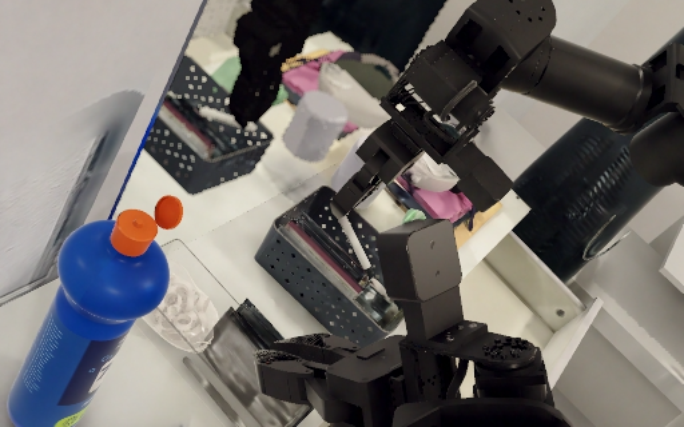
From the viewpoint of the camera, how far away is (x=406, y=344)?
0.492m

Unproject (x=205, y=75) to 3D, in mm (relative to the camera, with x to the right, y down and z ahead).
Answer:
(-115, -116, 631)

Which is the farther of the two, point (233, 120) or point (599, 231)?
point (599, 231)

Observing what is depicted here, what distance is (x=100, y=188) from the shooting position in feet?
2.334

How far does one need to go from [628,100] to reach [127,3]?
58.3 centimetres

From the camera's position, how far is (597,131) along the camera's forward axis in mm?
1409

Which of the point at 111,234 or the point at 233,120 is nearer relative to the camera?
the point at 111,234

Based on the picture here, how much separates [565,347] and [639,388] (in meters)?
1.404

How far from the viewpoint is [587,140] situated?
141.6 cm

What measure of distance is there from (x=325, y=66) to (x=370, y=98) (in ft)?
0.776

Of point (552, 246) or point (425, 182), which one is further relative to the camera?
point (552, 246)

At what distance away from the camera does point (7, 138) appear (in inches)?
21.05

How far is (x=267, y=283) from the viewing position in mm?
935

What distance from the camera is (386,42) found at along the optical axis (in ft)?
3.071

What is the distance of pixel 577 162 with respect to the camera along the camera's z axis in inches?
55.67

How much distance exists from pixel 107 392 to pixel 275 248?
0.273m

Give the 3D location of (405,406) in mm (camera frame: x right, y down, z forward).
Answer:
(37, 113, 441)
